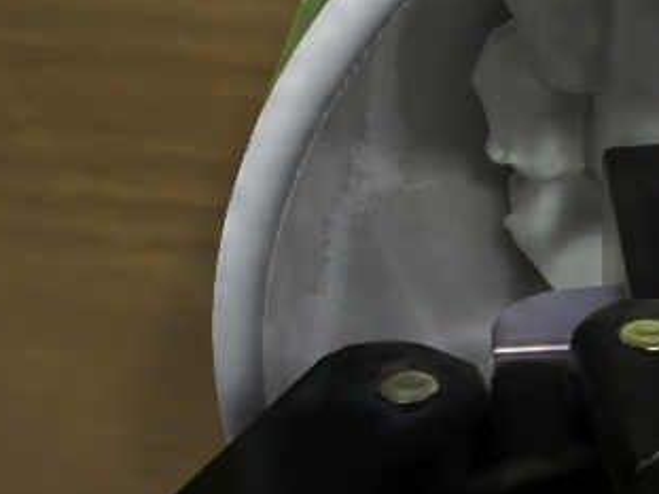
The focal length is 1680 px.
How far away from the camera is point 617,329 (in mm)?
126

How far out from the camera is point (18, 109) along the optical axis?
8.86 inches

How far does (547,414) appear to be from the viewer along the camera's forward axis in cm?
12.6

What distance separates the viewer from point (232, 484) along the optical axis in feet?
0.365

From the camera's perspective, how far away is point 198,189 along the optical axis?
0.229 meters

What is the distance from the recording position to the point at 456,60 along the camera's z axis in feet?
0.597
